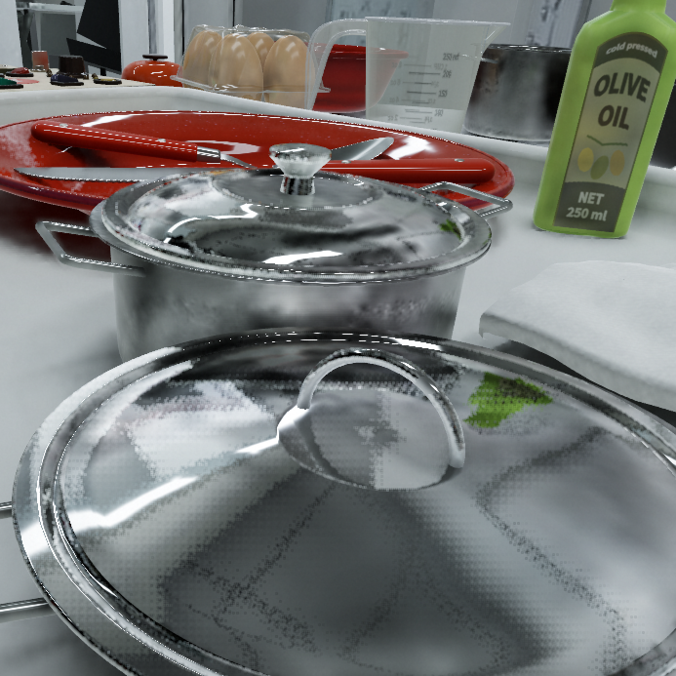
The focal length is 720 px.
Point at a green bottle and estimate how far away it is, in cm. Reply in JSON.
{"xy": [605, 105], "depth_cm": 30.3}
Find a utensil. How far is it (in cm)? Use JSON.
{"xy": [125, 142], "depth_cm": 37.5}
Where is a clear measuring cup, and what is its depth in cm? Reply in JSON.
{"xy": [434, 93], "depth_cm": 46.8}
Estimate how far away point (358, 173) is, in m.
0.312
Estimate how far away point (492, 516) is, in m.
0.086
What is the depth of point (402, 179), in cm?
31.4
